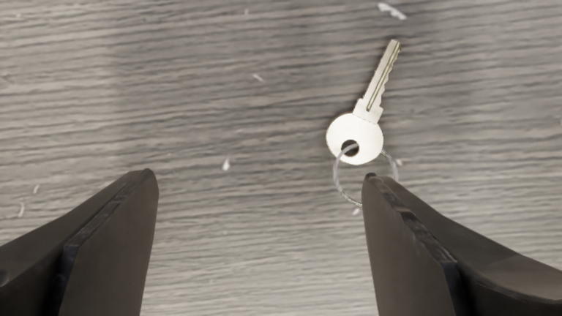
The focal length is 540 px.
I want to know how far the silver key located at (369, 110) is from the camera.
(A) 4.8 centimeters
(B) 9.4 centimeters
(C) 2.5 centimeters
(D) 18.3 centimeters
(D)
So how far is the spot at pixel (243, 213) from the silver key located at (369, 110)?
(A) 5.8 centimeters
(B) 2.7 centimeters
(A)
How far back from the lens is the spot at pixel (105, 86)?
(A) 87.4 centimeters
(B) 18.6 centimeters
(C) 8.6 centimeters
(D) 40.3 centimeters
(B)
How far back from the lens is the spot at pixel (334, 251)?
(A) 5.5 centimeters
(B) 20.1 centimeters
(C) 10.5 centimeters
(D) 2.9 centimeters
(B)
